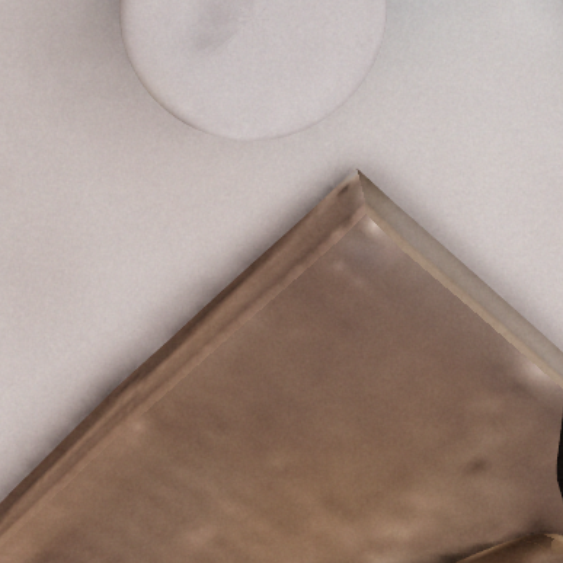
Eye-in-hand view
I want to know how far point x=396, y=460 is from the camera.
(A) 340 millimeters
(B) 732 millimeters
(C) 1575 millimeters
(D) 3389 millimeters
(A) 340 millimeters
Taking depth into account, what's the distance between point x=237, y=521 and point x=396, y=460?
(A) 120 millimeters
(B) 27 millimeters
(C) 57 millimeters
(C) 57 millimeters
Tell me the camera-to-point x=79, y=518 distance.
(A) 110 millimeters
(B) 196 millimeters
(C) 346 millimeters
(C) 346 millimeters
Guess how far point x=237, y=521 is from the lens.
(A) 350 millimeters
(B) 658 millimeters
(A) 350 millimeters
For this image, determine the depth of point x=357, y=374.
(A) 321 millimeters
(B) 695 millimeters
(A) 321 millimeters
